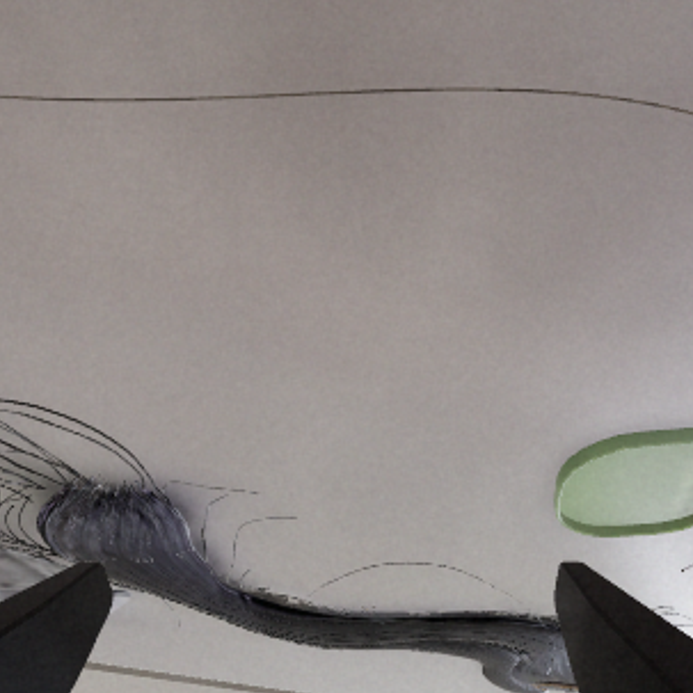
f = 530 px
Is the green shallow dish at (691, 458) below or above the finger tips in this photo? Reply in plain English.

In the photo, the green shallow dish at (691, 458) is above the finger tips.

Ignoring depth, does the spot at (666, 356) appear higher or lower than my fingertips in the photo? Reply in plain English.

In the photo, the spot at (666, 356) appears higher than the fingertips.

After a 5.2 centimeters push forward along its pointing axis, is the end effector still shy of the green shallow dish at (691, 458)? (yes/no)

Yes

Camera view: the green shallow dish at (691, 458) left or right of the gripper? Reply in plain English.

With the gripper as reference, the green shallow dish at (691, 458) sits to the right.

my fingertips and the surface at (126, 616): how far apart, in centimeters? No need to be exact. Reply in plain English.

The straight-line distance between the gripper tips and the surface at (126, 616) is 28 centimeters.

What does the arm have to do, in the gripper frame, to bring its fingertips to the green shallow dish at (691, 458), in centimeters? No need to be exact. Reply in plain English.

In the end effector's own frame, reaching the green shallow dish at (691, 458) takes a move of 12 centimeters to the right, 3 centimeters down and 8 centimeters forward.

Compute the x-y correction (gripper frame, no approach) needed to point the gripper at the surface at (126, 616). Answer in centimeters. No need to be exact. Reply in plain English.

In gripper coordinates, pointing the fingers straight at the surface at (126, 616) calls for a shift of 15 centimeters to the left and 19 centimeters down.

